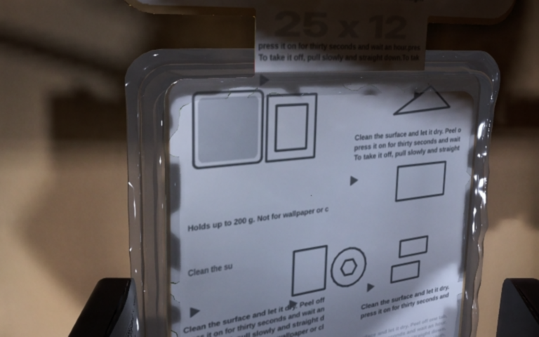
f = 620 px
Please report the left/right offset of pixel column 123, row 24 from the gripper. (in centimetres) 4.8 centimetres to the left
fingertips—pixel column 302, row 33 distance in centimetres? 5.7 centimetres
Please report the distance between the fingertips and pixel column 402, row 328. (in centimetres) 3.3 centimetres
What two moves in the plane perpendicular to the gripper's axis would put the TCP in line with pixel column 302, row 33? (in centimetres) 0.3 centimetres to the left; 5.7 centimetres up
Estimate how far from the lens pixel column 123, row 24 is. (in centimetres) 16.4 centimetres
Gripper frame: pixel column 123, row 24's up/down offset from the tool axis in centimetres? 5.6 centimetres up
